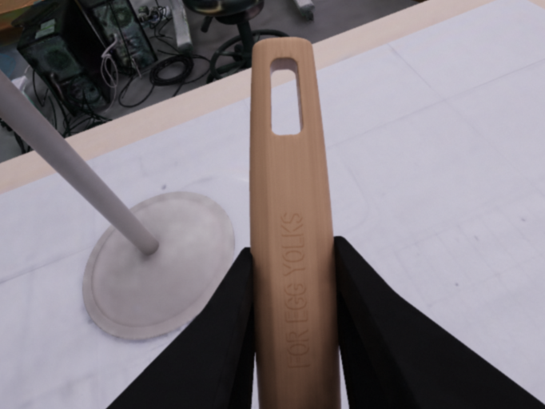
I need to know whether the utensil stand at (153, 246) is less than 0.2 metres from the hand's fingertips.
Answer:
no
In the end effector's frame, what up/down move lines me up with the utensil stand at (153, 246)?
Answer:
down 0.159 metres
